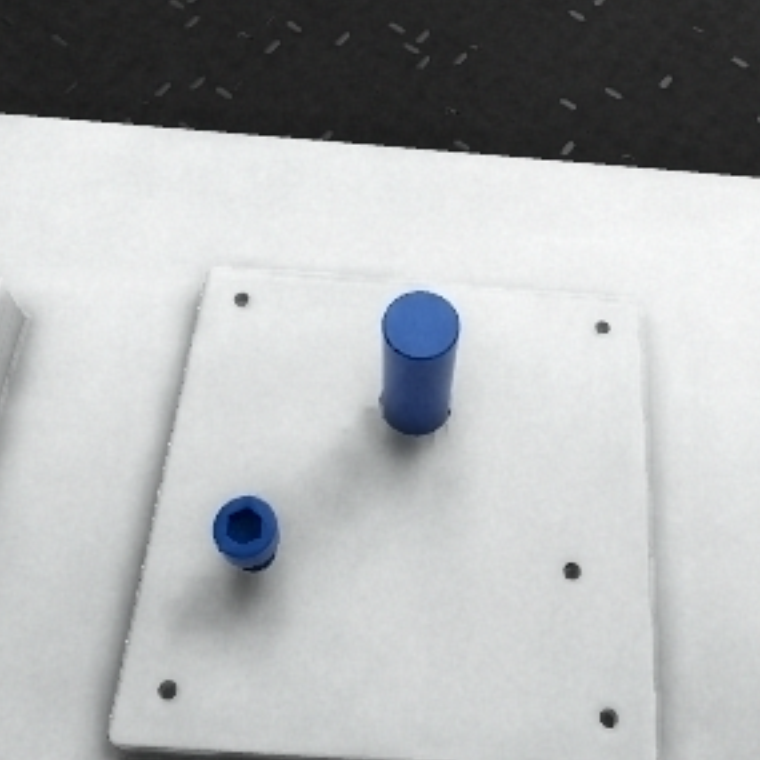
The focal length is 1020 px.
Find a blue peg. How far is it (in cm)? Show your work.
Pixel: (422, 366)
Edge pixels: (382, 362), (456, 362)
Size in the image = 456 − 382 = 74 px
Physical size ≈ 1.6 cm
Depth = focal length × physical size ÷ size in the image = 1020 × 1.6 ÷ 74 = 22.1 cm
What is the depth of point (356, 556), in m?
0.224
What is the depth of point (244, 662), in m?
0.211
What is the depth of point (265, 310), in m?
0.253
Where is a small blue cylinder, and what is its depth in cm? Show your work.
Pixel: (236, 537)
Edge pixels: (246, 496), (246, 570)
Size in the image = 570 − 496 = 74 px
Physical size ≈ 1.5 cm
Depth = focal length × physical size ÷ size in the image = 1020 × 1.5 ÷ 74 = 20.7 cm
